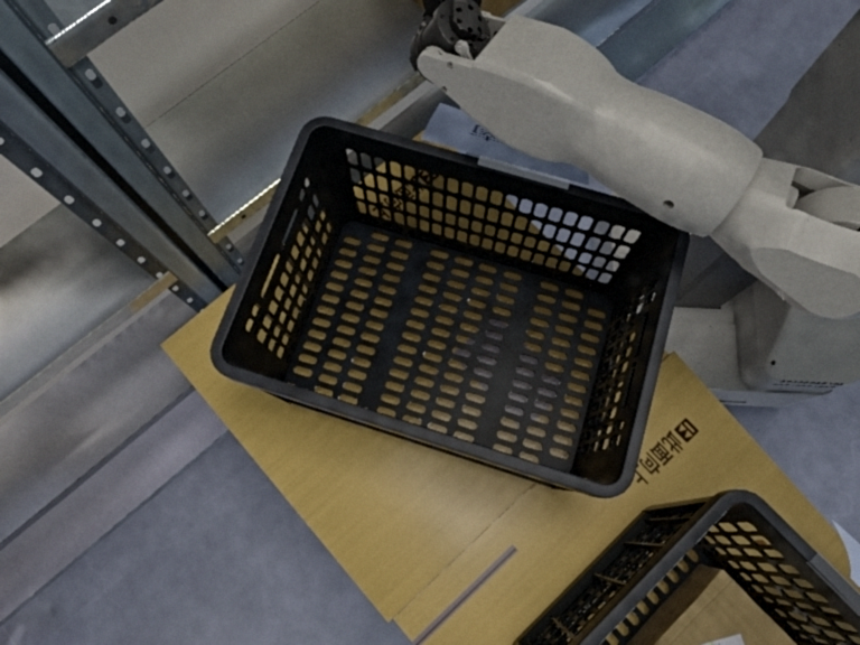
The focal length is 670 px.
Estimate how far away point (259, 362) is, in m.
0.857
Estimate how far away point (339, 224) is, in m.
1.016
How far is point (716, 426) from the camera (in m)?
0.967
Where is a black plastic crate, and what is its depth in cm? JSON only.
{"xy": [599, 475], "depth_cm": 77.2}
